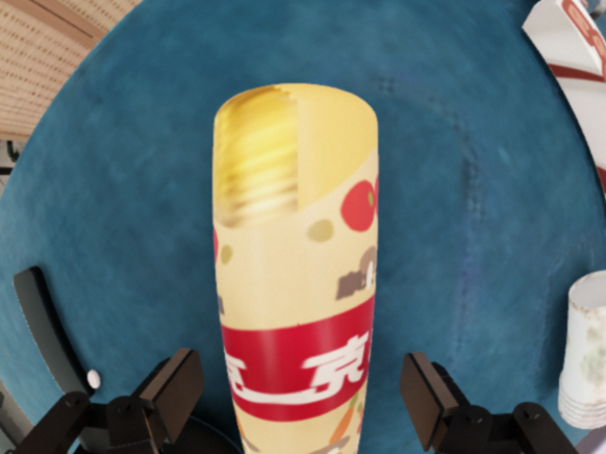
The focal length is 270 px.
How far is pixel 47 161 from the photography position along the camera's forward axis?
5.09 inches

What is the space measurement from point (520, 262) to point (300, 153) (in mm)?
151

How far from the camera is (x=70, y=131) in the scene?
126 mm

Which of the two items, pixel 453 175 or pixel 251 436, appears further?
pixel 453 175

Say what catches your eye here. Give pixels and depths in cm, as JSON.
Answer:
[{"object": "black phone", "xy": [55, 345], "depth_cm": 13.5}, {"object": "white paper cups", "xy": [597, 296], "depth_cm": 10.0}, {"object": "yellow bottle", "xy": [325, 220], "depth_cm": 7.1}]

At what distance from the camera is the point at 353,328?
0.079 m

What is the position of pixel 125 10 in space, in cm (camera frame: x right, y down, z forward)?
(-54.4, -64.1, 50.5)

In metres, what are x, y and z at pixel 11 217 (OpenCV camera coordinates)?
(-0.250, -0.007, 0.136)

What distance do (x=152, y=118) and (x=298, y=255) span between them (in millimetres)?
118

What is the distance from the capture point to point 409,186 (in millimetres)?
125

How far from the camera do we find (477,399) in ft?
0.457

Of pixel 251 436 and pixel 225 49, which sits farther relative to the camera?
pixel 225 49

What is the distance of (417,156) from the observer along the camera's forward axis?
0.123 metres

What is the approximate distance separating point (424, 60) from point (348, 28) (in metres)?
0.044

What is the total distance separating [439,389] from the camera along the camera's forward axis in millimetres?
68

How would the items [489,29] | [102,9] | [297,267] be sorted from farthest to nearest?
1. [102,9]
2. [489,29]
3. [297,267]

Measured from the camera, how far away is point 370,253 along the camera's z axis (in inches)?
3.24

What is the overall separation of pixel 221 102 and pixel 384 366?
0.550 ft
